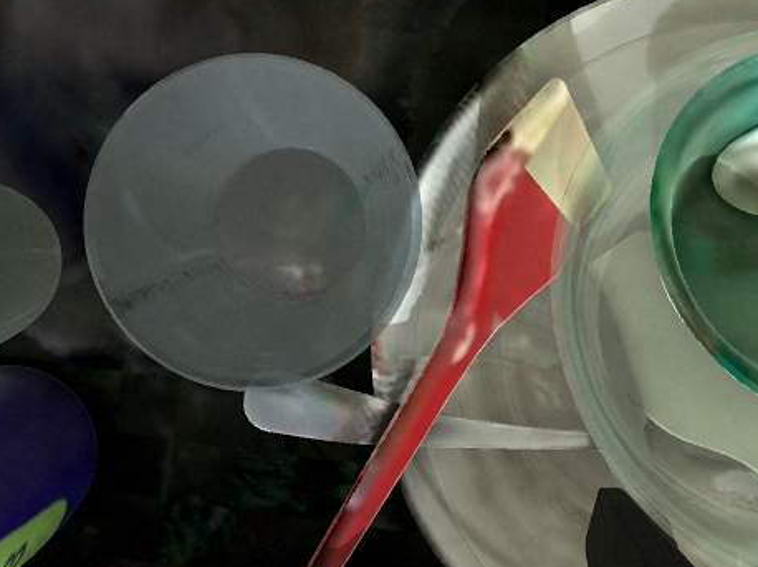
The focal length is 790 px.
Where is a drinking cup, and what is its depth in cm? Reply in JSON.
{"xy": [263, 187], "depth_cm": 31.9}
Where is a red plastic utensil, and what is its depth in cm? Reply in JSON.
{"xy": [517, 252], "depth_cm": 25.6}
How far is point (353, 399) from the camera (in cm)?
25.7
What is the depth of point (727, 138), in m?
0.28
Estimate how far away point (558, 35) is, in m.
0.28
